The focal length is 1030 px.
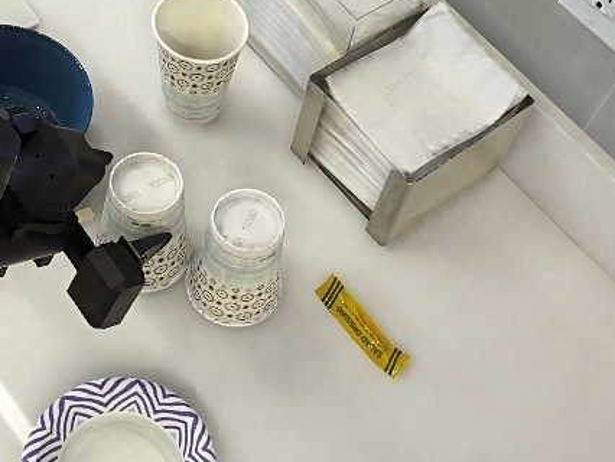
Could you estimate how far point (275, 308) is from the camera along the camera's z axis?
927 millimetres

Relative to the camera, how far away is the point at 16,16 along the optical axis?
104.4cm

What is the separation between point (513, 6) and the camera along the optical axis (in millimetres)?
948

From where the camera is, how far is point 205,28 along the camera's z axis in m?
0.993

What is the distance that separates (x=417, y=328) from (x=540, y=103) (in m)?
0.239

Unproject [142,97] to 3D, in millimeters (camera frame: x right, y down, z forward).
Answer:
(-165, -133, 1025)

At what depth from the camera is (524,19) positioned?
945 millimetres

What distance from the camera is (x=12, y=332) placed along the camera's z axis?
2.876ft

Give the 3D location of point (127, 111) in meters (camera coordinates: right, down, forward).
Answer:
(-0.177, -0.117, 1.013)

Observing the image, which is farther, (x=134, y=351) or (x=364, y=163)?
(x=364, y=163)

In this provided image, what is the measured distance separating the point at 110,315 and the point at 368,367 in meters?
0.263

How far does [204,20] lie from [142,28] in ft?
0.364

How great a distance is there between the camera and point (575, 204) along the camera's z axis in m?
0.996

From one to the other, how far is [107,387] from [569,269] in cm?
46.1

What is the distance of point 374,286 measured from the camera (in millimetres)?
960
